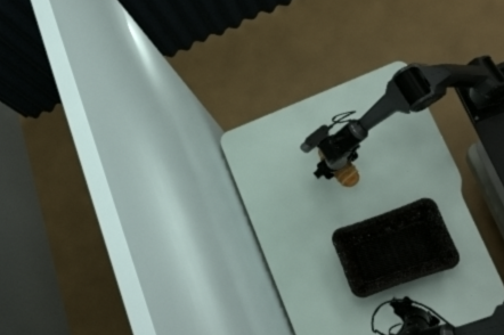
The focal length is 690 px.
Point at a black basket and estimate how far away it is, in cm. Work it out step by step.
Pixel: (428, 252)
Edge pixels: (342, 267), (448, 229)
Size in the image = sqrt((448 - 342)^2 + (267 - 229)^2) = 113 px
Real size: about 29.4 cm
Distance = focal length * real size / size in the image = 690 * 29.4 / 113 = 179.5 cm
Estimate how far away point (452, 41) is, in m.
2.81
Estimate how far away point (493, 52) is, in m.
2.74
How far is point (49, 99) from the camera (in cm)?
326.1
